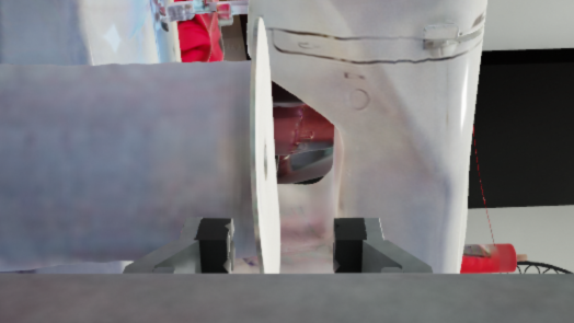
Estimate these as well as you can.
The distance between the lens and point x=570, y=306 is 14.7 cm.
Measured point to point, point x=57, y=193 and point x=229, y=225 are 7.8 cm apart.
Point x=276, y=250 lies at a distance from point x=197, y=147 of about 8.5 cm.
